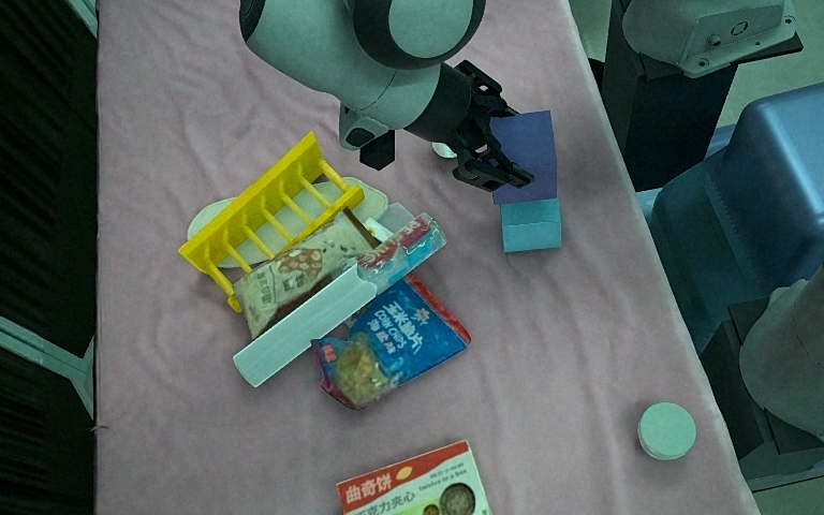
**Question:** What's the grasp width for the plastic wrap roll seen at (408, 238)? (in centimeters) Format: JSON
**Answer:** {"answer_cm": 4.6}

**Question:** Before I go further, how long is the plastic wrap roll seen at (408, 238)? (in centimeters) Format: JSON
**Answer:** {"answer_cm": 28.8}

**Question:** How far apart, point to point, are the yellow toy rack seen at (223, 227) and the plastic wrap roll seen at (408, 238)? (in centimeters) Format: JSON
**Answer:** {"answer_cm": 23.1}

